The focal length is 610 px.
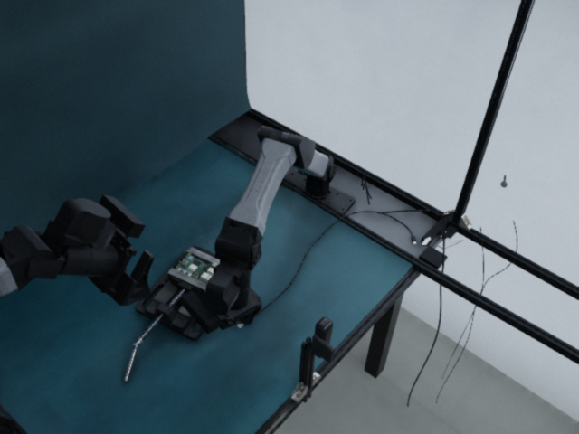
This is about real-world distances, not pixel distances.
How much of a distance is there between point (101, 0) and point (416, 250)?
2.997ft

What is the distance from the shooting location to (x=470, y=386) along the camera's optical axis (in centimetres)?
205.7

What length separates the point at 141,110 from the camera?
60.30 inches

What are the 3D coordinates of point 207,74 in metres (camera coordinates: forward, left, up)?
(1.657, 0.222, 0.386)

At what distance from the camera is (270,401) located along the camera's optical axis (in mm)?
1203

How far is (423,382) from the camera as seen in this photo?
81.24 inches

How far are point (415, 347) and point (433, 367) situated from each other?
94 mm

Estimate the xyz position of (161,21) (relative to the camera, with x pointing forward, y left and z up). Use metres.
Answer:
(1.439, 0.301, 0.461)

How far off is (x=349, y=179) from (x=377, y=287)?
376mm

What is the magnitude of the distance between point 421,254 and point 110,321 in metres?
0.733

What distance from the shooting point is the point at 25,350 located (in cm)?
126.9

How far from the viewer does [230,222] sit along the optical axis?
1134mm

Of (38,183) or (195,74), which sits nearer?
(38,183)

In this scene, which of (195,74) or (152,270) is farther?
(195,74)

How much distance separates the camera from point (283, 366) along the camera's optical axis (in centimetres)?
125.9

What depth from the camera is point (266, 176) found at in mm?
1158

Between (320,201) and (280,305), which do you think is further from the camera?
(320,201)
